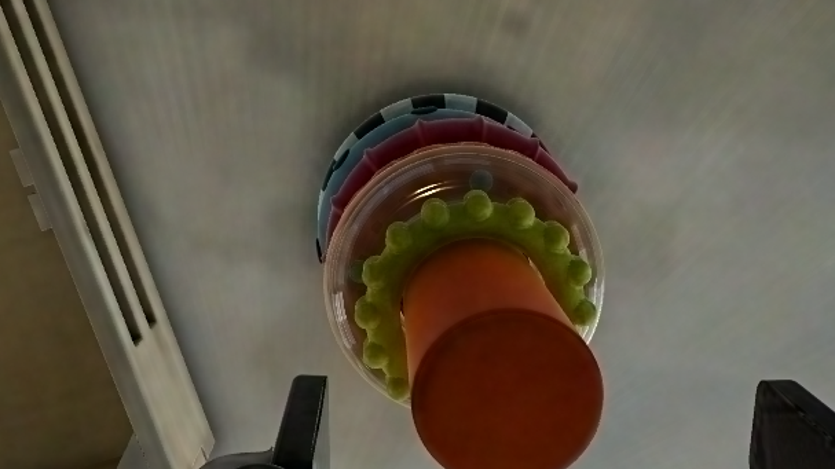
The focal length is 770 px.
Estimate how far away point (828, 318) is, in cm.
35.4
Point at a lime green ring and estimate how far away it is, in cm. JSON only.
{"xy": [378, 274], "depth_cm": 20.8}
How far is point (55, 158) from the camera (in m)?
0.290
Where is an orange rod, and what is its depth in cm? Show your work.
Position in the image: (479, 356)
Endpoints: (414, 419), (565, 314)
Size in pixels = sqrt((565 - 414)^2 + (419 - 314)^2) = 184 px
Real size: about 3.8 cm
Depth = focal length * real size / size in pixels = 770 * 3.8 / 184 = 15.9 cm
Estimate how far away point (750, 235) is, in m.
0.347
